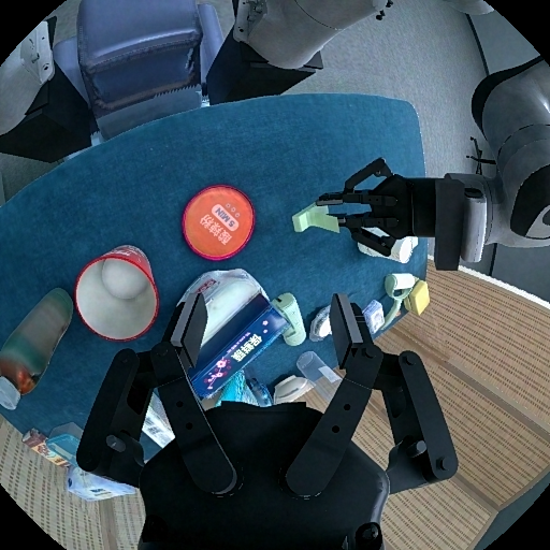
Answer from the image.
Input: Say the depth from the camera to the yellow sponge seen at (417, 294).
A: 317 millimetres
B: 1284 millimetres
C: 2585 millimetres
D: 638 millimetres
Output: D: 638 millimetres
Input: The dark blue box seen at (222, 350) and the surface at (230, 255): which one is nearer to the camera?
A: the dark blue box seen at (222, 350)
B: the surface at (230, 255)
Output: A: the dark blue box seen at (222, 350)
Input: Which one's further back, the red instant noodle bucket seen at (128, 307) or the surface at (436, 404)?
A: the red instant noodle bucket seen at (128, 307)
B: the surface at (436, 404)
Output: A: the red instant noodle bucket seen at (128, 307)
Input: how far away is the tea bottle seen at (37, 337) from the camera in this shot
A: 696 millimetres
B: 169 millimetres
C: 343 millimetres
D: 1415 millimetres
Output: B: 169 millimetres
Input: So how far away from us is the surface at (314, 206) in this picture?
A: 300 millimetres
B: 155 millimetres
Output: A: 300 millimetres
